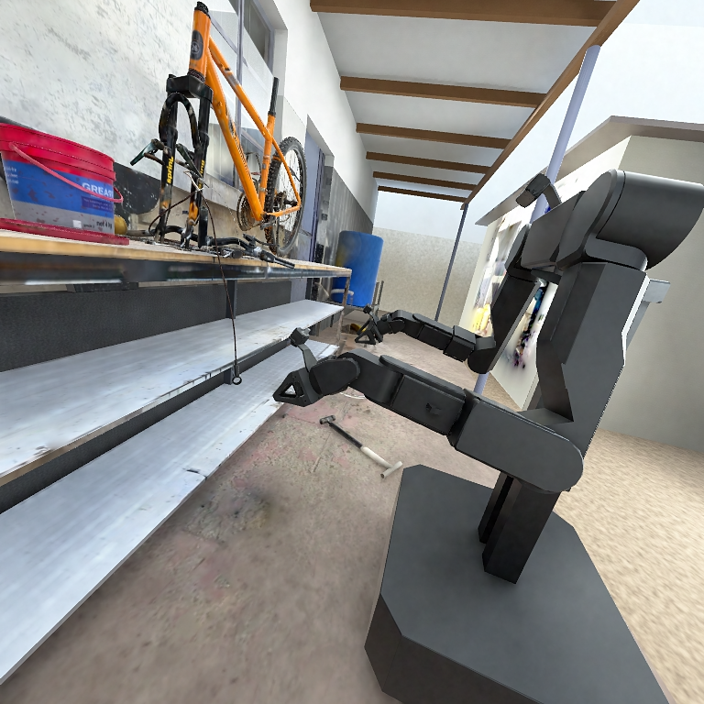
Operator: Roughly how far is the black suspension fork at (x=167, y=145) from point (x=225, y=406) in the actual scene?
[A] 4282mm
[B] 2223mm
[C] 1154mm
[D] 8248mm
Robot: [C]
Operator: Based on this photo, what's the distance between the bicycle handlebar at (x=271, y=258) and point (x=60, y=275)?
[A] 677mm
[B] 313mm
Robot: [A]
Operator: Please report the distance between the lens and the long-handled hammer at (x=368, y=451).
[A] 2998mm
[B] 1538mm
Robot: [B]
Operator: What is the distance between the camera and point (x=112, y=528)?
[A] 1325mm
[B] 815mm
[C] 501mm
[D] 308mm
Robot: [B]
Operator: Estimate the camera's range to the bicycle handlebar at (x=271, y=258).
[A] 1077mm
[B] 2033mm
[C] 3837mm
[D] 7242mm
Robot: [A]
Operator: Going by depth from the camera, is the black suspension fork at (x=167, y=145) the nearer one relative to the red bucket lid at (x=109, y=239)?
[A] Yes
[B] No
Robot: [B]
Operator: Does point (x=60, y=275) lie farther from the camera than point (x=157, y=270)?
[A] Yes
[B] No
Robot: [B]
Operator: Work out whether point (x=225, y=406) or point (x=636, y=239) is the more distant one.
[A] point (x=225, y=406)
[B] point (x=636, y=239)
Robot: [A]
